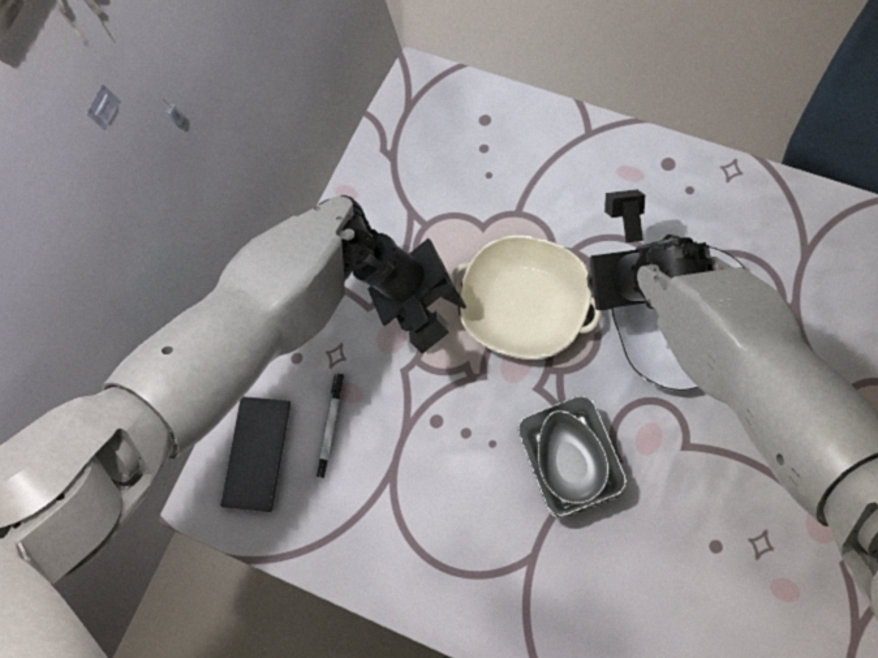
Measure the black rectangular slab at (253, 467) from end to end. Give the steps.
Physical size ≈ 14.8 cm
Edge pixels: (246, 509), (265, 398)
Size in pixels = √((265 − 246)² + (509 − 398)²) = 113 px
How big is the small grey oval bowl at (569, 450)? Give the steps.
Physical size ≈ 10.8 cm
Edge pixels: (573, 415), (573, 504)
Size in pixels = 504 − 415 = 89 px
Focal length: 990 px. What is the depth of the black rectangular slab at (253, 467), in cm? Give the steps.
Depth = focal length × physical size / size in pixels = 990 × 14.8 / 113 = 129.7 cm
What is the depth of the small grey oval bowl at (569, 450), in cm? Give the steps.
Depth = focal length × physical size / size in pixels = 990 × 10.8 / 89 = 120.1 cm
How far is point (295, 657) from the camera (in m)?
1.94
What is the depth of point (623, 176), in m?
1.40
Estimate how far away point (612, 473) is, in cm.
123.8
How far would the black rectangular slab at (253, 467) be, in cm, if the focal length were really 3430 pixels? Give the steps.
Depth = focal length × physical size / size in pixels = 3430 × 14.8 / 113 = 449.2 cm
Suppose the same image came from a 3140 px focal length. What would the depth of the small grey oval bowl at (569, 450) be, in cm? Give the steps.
Depth = focal length × physical size / size in pixels = 3140 × 10.8 / 89 = 381.0 cm
